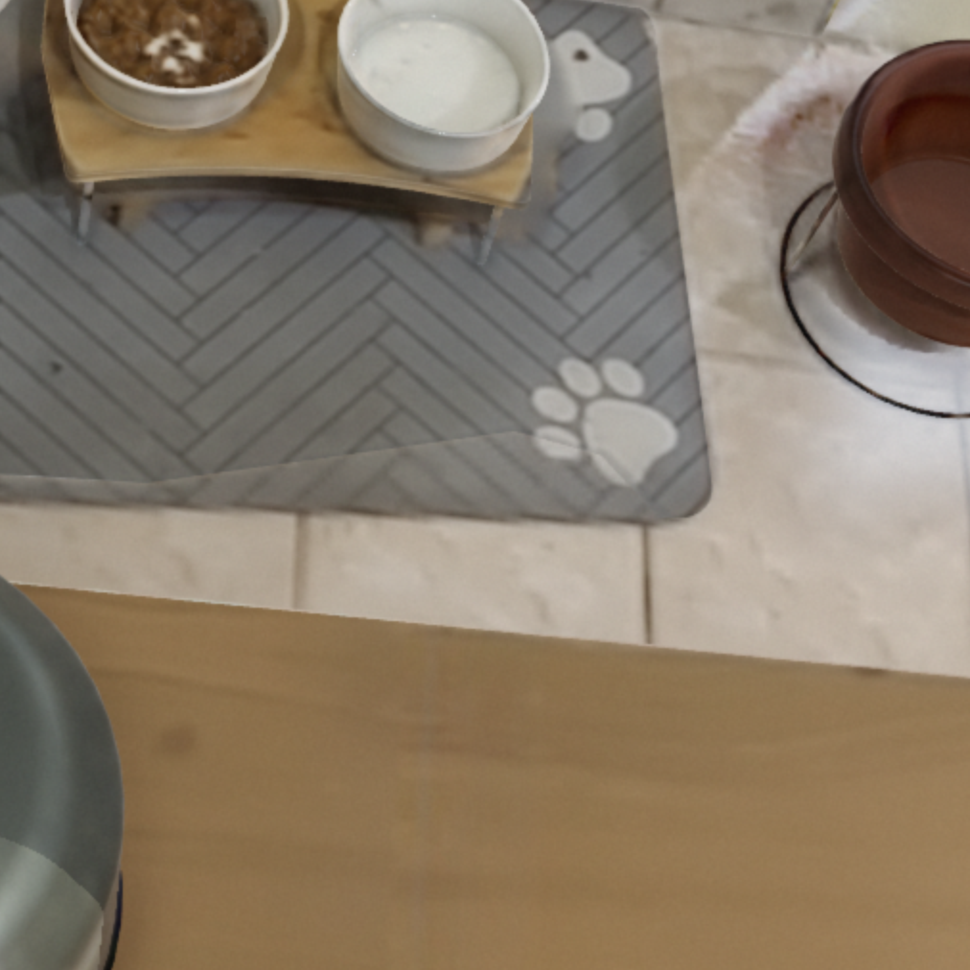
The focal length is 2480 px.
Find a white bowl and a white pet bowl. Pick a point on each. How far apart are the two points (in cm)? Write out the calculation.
White bowl: at (188, 25), depth ≈ 145.5 cm
White pet bowl: at (459, 52), depth ≈ 150.1 cm
Gap in the image plane ≈ 15.9 cm
Depth gap = 150.1 − 145.5 = 4.6 cm
Total distance = √(gap in the image plane² + depth gap²) = √(15.9² + 4.6²) = 16.6 cm
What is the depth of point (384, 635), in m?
0.533
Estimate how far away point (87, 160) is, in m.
1.420
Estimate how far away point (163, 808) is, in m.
0.504
